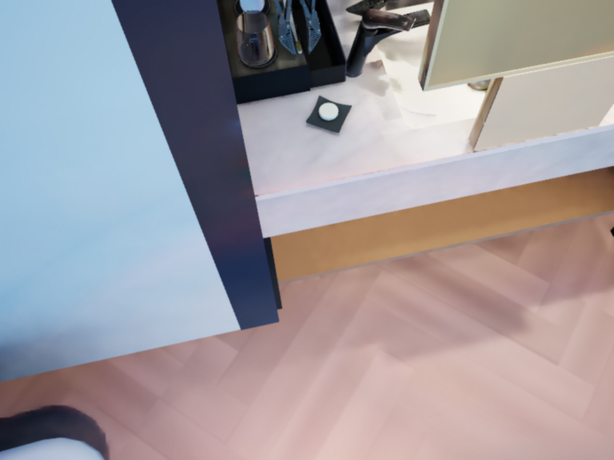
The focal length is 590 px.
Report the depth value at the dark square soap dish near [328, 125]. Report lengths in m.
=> 1.32
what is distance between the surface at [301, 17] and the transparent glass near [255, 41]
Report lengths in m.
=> 0.28
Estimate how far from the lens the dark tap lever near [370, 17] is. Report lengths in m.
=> 1.25
